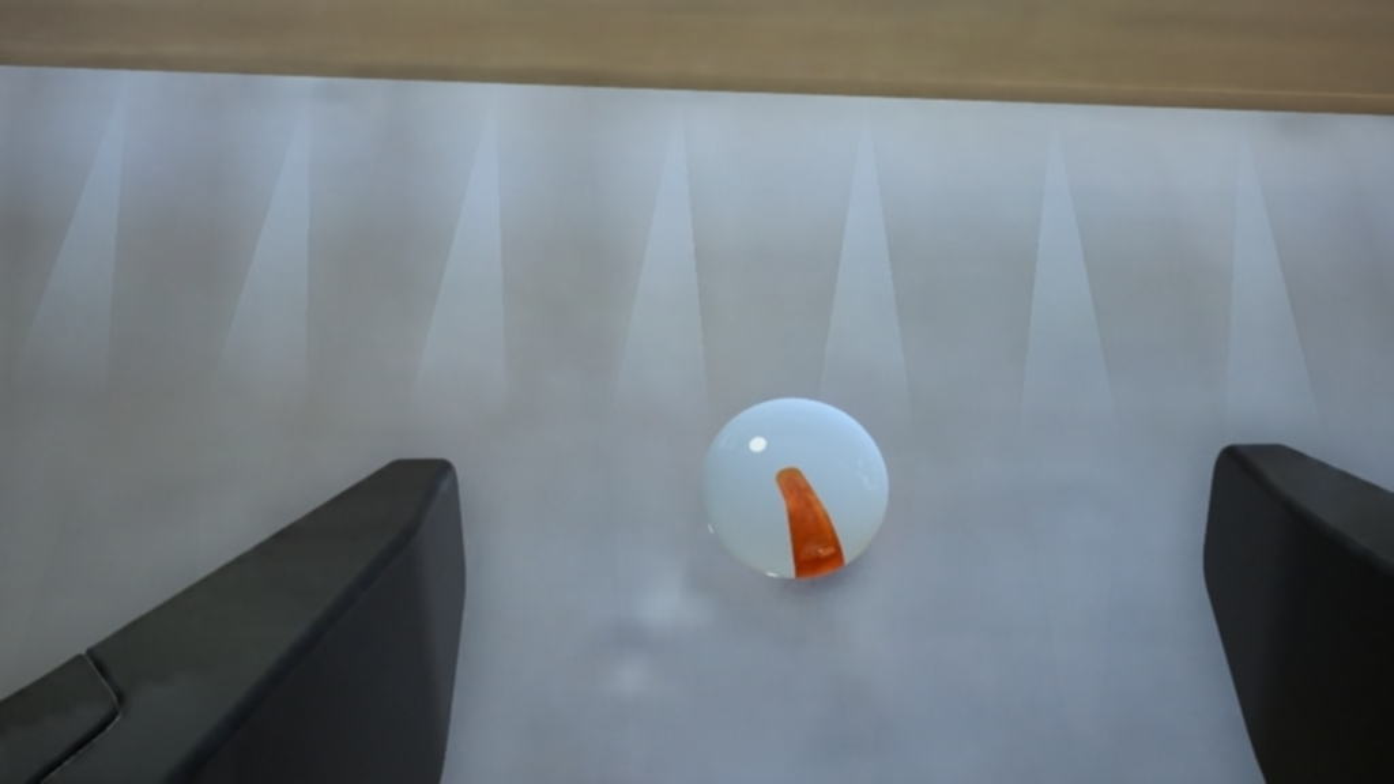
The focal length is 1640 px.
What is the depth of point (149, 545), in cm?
15.8
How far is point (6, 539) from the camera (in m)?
0.159
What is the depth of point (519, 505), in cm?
16.0
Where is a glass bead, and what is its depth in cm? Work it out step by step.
Position in the image: (814, 485)
Opposite edges: (699, 488), (888, 488)
Size in the image = 888 - 699 = 189 px
Physical size: about 1.8 cm
Depth = focal length * physical size / size in the image = 1640 * 1.8 / 189 = 15.6 cm
